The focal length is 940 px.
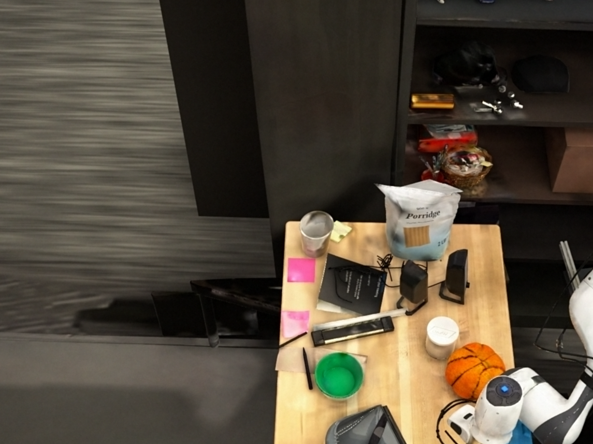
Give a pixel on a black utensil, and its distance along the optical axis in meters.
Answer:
[373, 442], 2.246 meters

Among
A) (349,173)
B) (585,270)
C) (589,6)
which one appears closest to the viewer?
(589,6)

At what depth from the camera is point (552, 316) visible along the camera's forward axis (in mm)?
3512

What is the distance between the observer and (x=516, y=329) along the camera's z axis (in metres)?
3.582

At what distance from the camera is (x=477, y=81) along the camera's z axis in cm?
268.9

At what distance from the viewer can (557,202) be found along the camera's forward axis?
295.6 centimetres

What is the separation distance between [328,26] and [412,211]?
51.0 centimetres

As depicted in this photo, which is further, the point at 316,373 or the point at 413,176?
the point at 413,176

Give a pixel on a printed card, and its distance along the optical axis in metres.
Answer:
(365, 293), 2.493 metres

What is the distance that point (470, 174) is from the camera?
2.912 meters

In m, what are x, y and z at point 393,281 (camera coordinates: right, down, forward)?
(0.261, 0.159, 2.529)

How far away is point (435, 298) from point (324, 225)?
359 millimetres

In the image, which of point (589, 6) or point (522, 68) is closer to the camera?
point (589, 6)

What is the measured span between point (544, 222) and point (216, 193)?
4.254 ft

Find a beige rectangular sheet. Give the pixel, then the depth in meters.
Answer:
[289, 355], 2.404 meters

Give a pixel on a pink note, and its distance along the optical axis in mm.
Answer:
(298, 269), 2556 mm

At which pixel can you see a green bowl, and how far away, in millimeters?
(347, 375), 2357 millimeters

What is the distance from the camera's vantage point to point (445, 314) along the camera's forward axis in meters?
2.466

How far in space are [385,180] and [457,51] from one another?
1.517 ft

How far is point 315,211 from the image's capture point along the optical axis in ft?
8.303

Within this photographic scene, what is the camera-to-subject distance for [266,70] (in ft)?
8.100

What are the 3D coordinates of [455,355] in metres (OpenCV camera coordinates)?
(0.389, 0.328, 2.316)

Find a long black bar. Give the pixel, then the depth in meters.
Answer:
[383, 325], 2.431 meters
